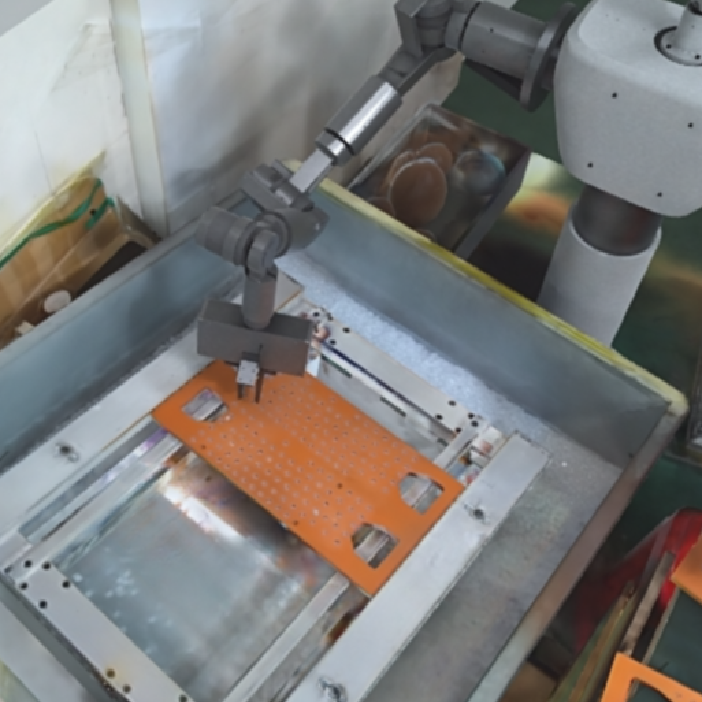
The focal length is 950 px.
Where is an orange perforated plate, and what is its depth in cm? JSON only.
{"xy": [277, 449], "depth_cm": 147.9}
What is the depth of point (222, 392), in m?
1.547
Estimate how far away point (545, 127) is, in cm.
309.6
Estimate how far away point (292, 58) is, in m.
2.059
